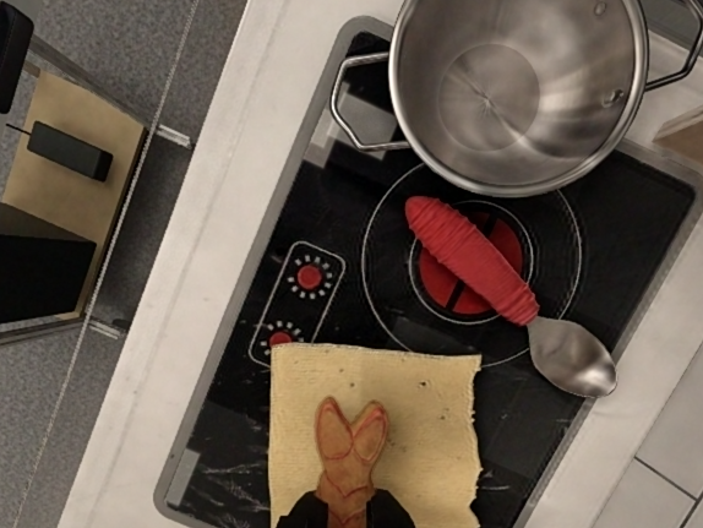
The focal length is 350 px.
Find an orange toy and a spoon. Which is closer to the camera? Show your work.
Orange toy: pixel (357, 486), depth: about 14.6 cm
Spoon: pixel (582, 360), depth: about 17.7 cm
Compare the depths: 14.6 < 17.7
Answer: orange toy
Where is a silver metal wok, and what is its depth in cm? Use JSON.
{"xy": [561, 75], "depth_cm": 15.9}
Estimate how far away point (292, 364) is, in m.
0.177
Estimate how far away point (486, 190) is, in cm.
14.2
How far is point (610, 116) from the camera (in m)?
0.144
